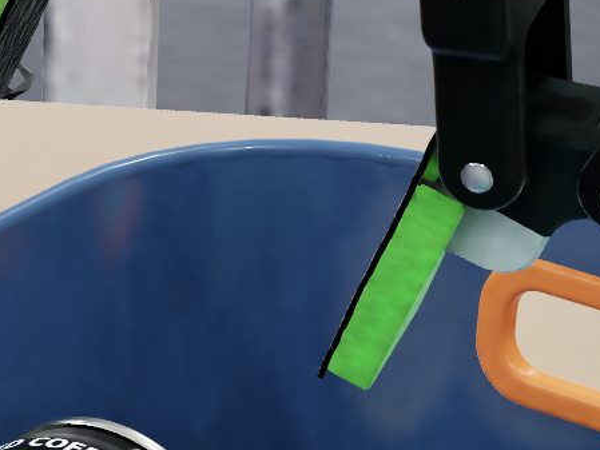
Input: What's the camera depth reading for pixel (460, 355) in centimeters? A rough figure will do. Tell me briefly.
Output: The distance from the camera to pixel (460, 355) is 67 centimetres.
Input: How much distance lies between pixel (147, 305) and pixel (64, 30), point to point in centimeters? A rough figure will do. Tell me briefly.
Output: The estimated distance from pixel (64, 30) to pixel (147, 305) is 102 centimetres.
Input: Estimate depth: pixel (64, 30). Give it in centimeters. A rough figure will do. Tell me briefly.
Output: Seen from the camera, pixel (64, 30) lies at a depth of 168 centimetres.
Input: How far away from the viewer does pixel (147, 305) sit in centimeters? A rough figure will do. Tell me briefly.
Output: Pixel (147, 305) is at a depth of 66 centimetres.
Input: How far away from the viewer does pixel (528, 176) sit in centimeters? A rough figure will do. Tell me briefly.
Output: The depth of pixel (528, 176) is 49 centimetres.
